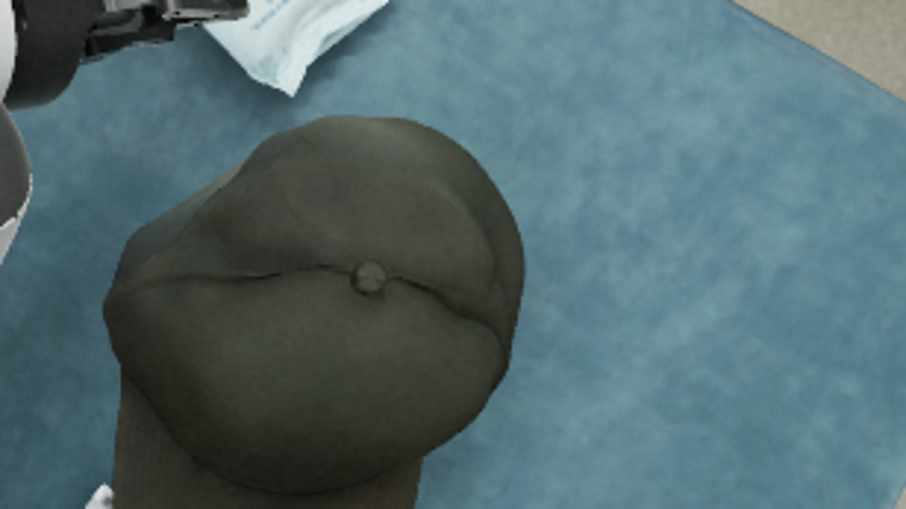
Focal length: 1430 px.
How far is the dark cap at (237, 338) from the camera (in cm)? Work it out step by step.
Actual size ~ 15.4 cm
Edges: (118, 270), (432, 450)
Apparent size = sqrt((432 - 118)**2 + (450 - 270)**2) = 362 px
Distance = focal length * actual size / apparent size = 1430 * 15.4 / 362 = 60.8 cm
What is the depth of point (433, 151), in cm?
65.1
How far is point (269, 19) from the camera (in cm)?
84.2
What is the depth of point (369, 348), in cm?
57.3
